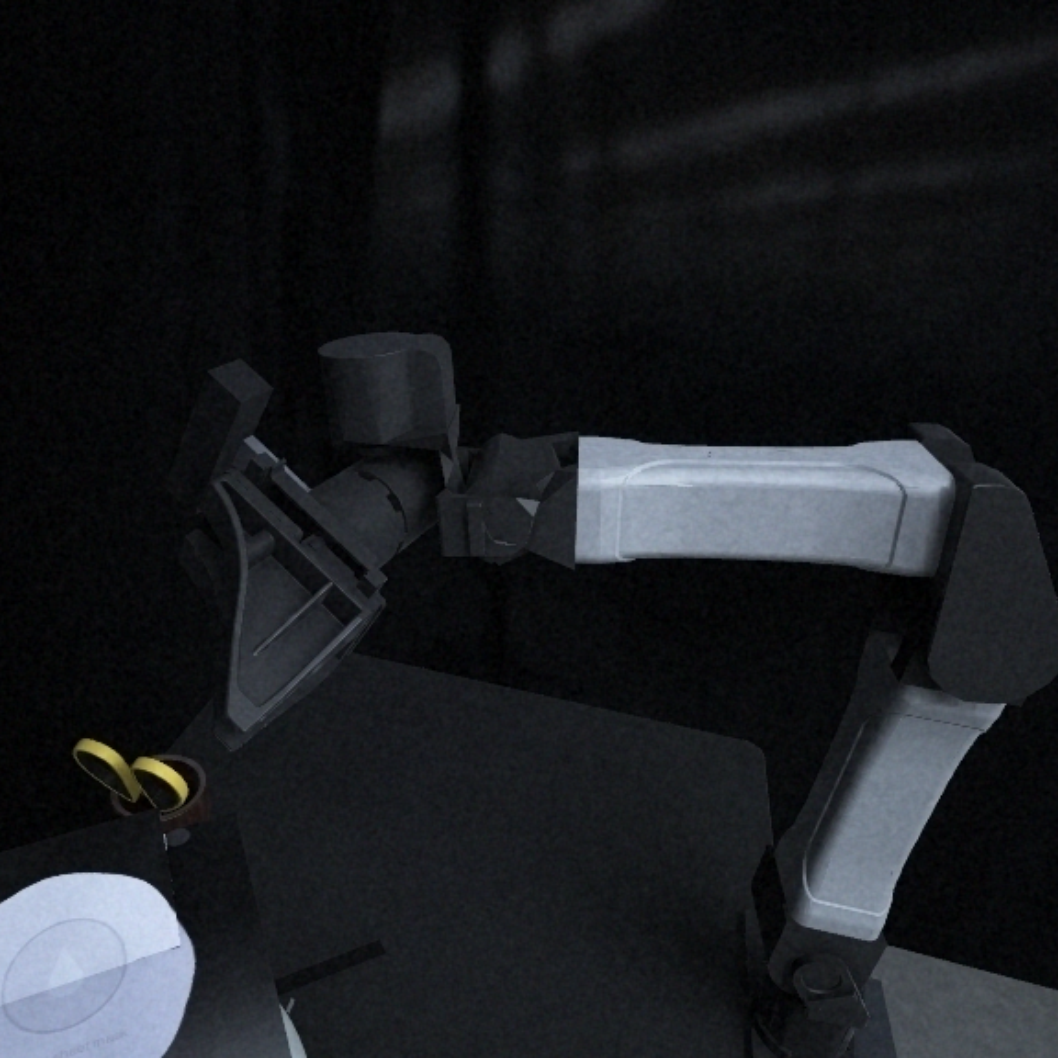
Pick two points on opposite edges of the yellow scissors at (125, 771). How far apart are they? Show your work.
Actual span ≈ 9.0 cm
Edge pixels: (75, 746), (184, 800)
Span in the image = √((184 - 75)² + (800 - 746)²) = 122 px
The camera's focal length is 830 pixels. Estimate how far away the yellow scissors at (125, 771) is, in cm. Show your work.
Depth = focal length × actual span / span in the image = 830 × 9.0 / 122 = 61.2 cm
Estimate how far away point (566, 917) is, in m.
0.709
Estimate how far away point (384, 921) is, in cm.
69.8
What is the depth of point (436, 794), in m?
0.830
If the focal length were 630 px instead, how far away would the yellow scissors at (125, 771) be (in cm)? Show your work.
Depth = focal length × actual span / span in the image = 630 × 9.0 / 122 = 46.5 cm
